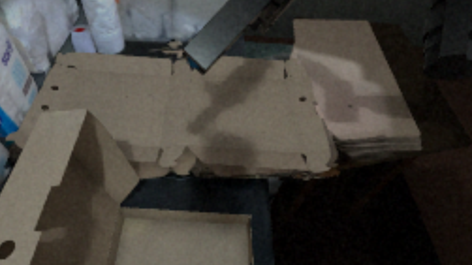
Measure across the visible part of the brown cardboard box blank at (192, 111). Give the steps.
Actual size ≈ 64.9 cm
Endpoints: (32, 105), (319, 116)
Size in pixels = √((319 − 32)² + (116 − 105)²) = 287 px
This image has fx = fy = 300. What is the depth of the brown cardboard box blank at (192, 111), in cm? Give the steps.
Distance = focal length × actual size ÷ size in pixels = 300 × 64.9 ÷ 287 = 67.8 cm
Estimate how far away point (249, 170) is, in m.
0.593
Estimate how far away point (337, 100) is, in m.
0.991
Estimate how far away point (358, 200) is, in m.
1.500
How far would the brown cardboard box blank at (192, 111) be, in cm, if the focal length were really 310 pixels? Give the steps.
Distance = focal length × actual size ÷ size in pixels = 310 × 64.9 ÷ 287 = 70.1 cm
